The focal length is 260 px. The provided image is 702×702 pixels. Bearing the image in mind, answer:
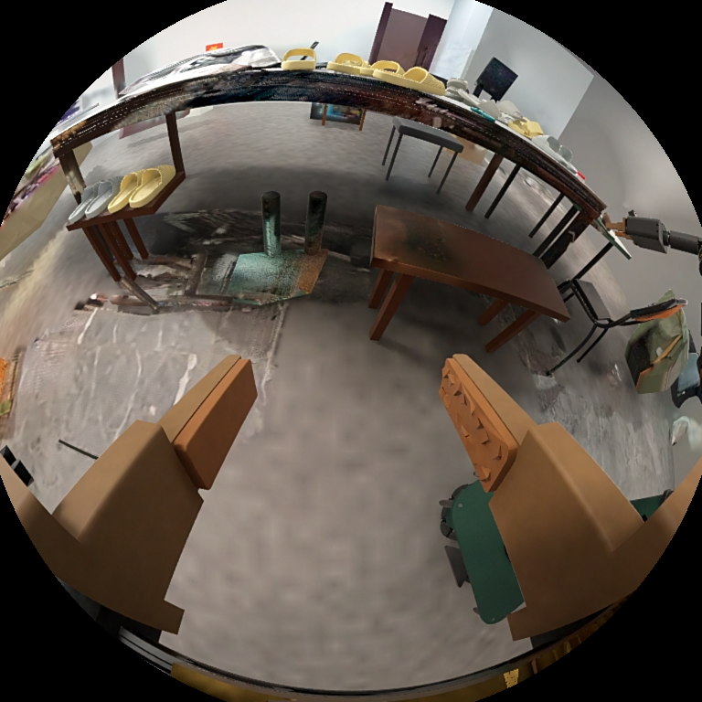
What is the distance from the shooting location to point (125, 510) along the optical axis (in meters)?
0.02

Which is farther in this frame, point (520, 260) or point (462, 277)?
point (520, 260)

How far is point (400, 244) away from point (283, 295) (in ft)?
1.65

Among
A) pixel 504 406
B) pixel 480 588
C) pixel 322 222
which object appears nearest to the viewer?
pixel 504 406

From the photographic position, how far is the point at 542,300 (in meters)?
0.63

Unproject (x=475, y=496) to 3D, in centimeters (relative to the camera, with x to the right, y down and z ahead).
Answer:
(31.6, 36.9, 52.4)

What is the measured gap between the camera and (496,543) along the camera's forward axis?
0.47 m

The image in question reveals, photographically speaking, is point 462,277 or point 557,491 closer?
point 557,491

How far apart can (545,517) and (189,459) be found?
0.06 metres

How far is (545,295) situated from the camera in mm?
649

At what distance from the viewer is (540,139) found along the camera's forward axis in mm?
611

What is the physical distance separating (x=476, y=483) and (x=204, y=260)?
4.083 ft

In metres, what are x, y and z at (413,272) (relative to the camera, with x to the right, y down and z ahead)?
(0.148, -0.185, 0.577)

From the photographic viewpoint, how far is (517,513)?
0.097ft

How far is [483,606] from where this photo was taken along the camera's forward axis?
373mm

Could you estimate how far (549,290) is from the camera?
2.213 ft

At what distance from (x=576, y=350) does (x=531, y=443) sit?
4.515 feet
